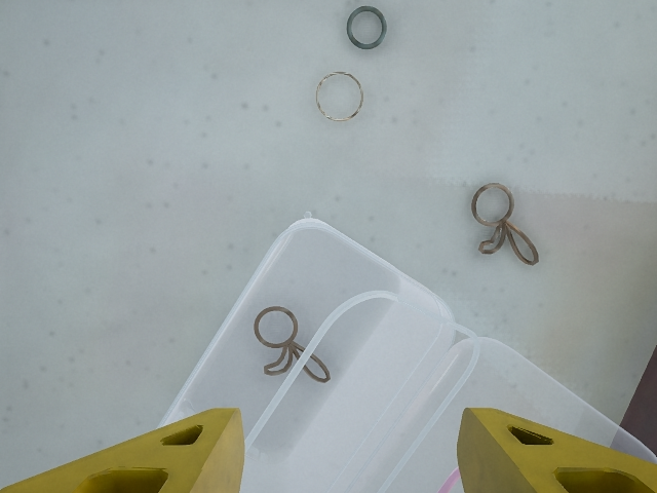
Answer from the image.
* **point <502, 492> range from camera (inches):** 2.6
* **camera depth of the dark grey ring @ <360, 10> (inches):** 7.1
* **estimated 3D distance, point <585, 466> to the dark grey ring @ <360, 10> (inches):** 7.0
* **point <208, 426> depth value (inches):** 2.9
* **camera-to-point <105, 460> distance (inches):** 2.5
